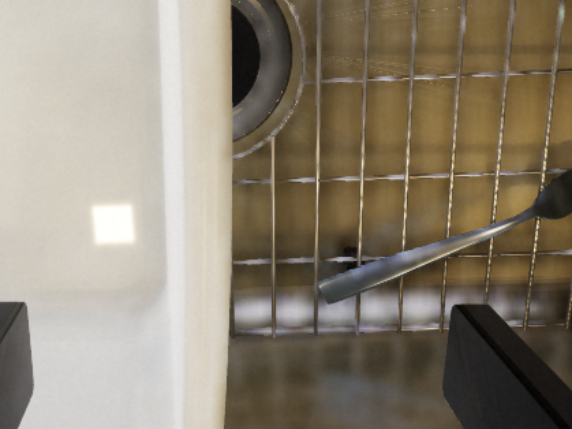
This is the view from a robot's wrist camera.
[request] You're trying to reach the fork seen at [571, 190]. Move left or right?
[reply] Right
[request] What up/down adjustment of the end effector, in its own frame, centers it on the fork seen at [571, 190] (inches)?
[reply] Down: 1.6 in
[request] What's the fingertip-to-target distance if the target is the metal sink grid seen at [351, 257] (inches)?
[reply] 10.0 in
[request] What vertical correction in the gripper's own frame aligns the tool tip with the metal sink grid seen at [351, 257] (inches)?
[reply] Down: 3.4 in
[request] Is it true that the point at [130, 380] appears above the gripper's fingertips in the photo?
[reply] No
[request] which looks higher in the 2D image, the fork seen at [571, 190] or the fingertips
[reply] The fork seen at [571, 190]
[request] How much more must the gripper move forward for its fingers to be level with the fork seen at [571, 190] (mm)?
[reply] 217 mm
